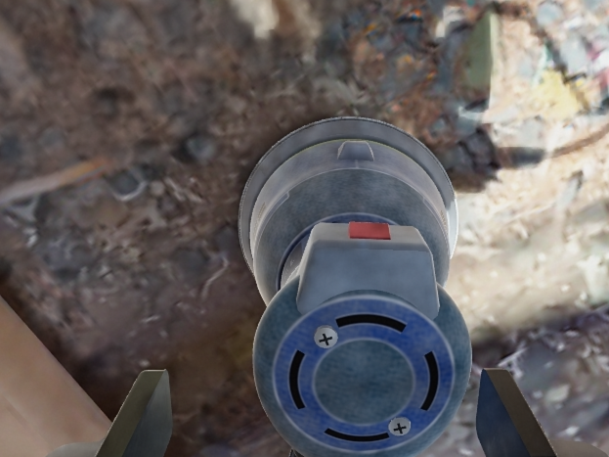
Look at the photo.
Input: Give the depth of pixel (393, 322) relative to the camera.
[A] 27.1 centimetres
[B] 15.0 centimetres
Output: B
Input: is pixel (90, 432) closer than 67 centimetres to the camera
[A] No
[B] Yes
Output: B
Input: How far are pixel (244, 199) and pixel (404, 254) from each other?
[A] 10.8 centimetres
[B] 15.8 centimetres
Output: B
Input: Check the photo: how much farther is pixel (7, 424) than pixel (404, 254)?
[A] 12.4 centimetres
[B] 111.1 centimetres
[C] 25.7 centimetres
[D] 53.4 centimetres
Output: A
Input: Based on this photo, what's the distance between pixel (393, 322) and pixel (441, 331)?
Output: 1.5 centimetres.
